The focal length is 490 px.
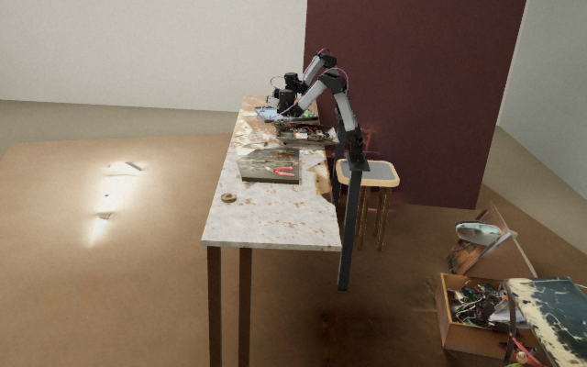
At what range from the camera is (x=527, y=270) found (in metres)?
2.646

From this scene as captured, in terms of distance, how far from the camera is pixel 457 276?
8.959 feet

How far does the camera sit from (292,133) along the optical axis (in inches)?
111.38

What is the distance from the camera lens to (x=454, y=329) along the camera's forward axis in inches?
94.81

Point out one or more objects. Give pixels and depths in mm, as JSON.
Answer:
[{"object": "dark mat", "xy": [255, 171], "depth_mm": 2302}]

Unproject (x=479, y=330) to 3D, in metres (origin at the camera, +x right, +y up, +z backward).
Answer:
(0.901, -0.714, -2.382)

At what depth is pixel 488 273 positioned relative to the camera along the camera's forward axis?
2.756 meters

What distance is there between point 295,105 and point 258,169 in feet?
1.304

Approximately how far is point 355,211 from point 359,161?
0.320 metres

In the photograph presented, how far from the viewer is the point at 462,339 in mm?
2421

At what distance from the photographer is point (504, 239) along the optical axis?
8.532 ft

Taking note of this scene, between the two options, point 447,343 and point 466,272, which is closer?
point 447,343

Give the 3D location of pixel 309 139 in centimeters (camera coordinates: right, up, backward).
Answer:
(8.9, 24.6, -271.8)

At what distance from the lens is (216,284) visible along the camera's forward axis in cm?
188.7

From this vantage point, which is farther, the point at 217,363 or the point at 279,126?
the point at 279,126

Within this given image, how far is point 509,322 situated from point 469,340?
0.211 meters

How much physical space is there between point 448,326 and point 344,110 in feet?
3.874

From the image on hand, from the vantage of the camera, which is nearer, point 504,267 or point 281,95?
point 281,95
